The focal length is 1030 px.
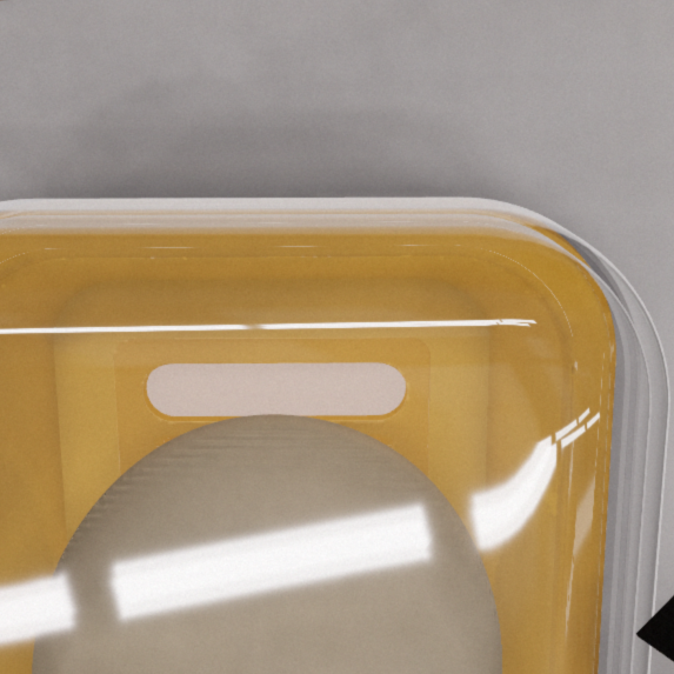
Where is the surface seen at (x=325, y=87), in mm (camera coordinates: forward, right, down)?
(157, -2, -38)

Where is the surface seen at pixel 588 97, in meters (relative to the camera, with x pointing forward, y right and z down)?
(0.157, 0.038, -0.037)

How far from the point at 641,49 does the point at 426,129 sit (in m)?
0.03

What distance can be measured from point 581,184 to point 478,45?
0.087 ft

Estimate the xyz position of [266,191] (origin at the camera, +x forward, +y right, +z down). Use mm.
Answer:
(160, -11, -23)

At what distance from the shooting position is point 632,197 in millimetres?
160

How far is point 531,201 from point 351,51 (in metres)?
0.04

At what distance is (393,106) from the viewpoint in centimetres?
15.7

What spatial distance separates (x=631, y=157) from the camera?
15.9cm

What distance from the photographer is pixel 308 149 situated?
0.521ft

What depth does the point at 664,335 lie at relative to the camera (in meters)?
0.17

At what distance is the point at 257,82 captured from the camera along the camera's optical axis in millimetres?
157

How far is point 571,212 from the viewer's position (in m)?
0.16

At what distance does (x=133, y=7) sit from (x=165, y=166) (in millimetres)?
24

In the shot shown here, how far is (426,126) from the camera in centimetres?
15.8

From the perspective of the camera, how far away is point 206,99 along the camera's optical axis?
0.516 feet
